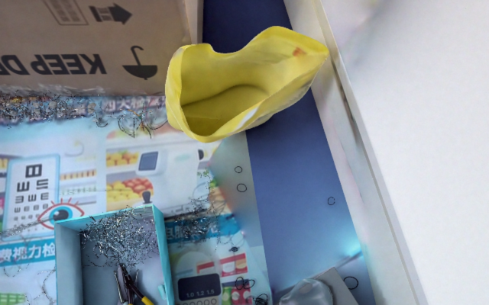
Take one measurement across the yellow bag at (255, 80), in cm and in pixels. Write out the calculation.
Actual size ~ 26.6 cm
Endpoints: (165, 101), (321, 66)
Apparent size = sqrt((321 - 165)**2 + (101 - 66)**2) = 160 px
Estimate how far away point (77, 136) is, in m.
0.776
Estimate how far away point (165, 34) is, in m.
0.622
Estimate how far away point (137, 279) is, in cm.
67.2
